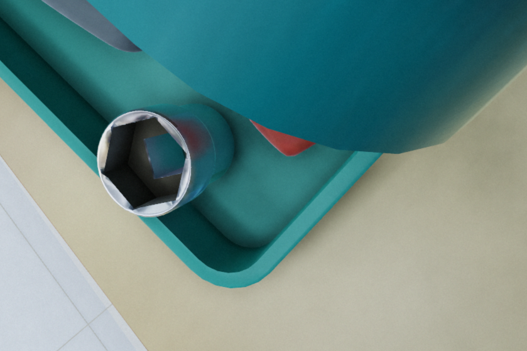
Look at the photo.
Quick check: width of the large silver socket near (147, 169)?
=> 3.0 centimetres.
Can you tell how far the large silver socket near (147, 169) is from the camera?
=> 20.9 centimetres.
